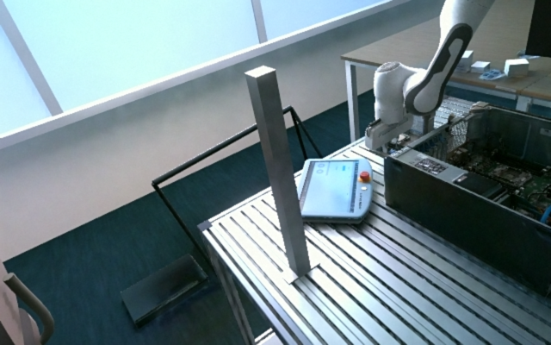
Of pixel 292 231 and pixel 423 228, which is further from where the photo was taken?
pixel 423 228

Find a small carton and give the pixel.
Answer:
(511,70)

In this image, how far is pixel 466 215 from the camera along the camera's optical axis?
32.35 inches

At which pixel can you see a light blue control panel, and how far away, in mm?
(340, 185), 1117 mm

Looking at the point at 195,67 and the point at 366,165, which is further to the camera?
the point at 195,67

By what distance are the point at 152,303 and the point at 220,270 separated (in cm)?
91.8

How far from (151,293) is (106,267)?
0.501 meters

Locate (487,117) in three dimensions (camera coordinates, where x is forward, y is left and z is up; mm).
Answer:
(1114, -656, 169)

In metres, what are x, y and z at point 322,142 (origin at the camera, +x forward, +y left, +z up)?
(3.098, -0.403, 0.255)

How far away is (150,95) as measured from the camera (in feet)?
8.627

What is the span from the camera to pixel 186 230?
1808mm

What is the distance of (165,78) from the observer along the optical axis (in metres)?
2.576

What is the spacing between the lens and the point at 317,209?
1047mm

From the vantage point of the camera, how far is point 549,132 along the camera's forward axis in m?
0.984

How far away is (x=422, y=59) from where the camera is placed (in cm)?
219.3

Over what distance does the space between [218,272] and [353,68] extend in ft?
6.153

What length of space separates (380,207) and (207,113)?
84.31 inches

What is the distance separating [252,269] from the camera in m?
0.948

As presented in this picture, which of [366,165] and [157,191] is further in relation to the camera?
[157,191]
